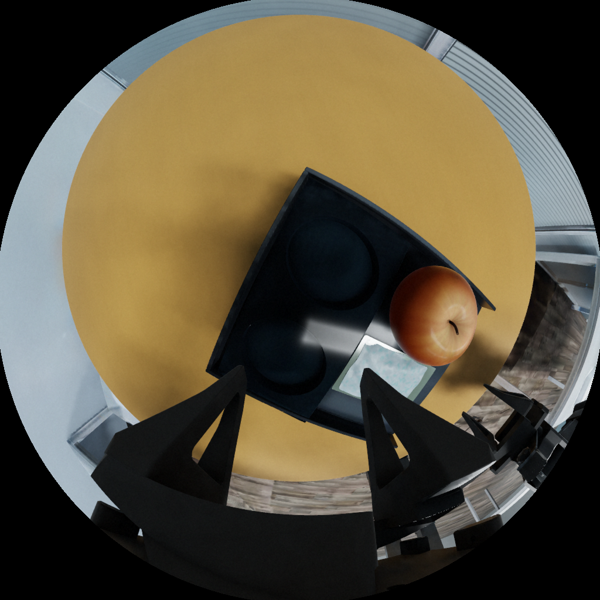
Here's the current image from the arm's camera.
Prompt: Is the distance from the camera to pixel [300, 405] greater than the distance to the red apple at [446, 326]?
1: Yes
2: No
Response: 1

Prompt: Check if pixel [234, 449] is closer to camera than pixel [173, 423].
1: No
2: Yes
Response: 1

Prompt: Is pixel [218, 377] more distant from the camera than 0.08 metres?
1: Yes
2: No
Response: 1

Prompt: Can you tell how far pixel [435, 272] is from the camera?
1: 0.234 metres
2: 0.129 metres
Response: 2

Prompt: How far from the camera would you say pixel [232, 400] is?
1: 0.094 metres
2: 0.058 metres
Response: 1

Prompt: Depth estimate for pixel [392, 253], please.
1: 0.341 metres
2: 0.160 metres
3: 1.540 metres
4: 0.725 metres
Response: 2

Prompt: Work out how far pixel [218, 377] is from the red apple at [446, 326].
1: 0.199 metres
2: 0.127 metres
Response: 1

